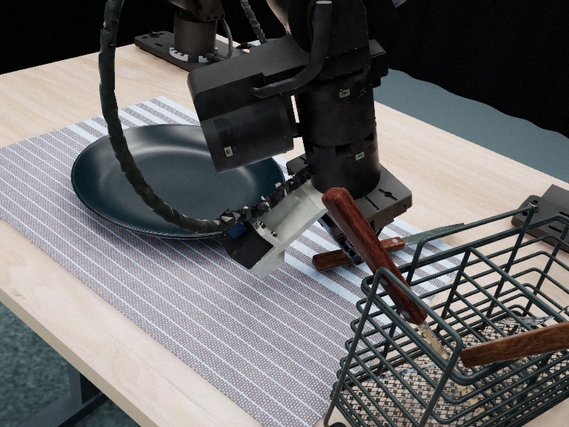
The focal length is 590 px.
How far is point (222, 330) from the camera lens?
18.34 inches

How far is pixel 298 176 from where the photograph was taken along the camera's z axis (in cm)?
45.7

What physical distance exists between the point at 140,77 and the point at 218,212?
1.160ft

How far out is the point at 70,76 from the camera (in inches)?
31.76

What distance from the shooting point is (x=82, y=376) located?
1.081m

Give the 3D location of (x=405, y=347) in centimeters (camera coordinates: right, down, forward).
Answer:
(9.9, 10.9, 48.3)

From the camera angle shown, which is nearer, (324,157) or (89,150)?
(324,157)

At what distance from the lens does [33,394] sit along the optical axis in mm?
1159

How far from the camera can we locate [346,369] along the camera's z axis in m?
0.367

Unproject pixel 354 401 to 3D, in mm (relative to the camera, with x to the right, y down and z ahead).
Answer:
(51, 137, 431)

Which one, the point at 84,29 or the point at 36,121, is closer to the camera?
the point at 36,121

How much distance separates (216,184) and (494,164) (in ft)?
1.252

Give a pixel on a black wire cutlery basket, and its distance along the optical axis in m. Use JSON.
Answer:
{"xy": [530, 377], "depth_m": 0.344}

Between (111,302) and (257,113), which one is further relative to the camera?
(111,302)

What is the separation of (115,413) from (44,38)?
140.2 cm

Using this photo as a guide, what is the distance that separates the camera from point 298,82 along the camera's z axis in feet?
1.231

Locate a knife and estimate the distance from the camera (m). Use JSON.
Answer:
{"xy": [347, 219], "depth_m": 0.315}

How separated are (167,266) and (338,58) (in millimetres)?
248

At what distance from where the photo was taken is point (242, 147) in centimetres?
40.3
